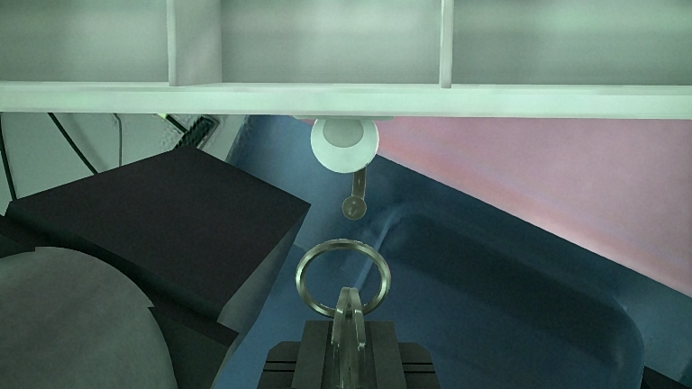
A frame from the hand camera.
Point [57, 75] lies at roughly 7.8 inches from the camera.
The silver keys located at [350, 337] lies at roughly 6.0 inches from the camera.
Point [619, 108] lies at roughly 5.7 inches from the camera.
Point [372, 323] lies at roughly 6.1 inches from the camera.
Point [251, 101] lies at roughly 6.0 inches from the camera.
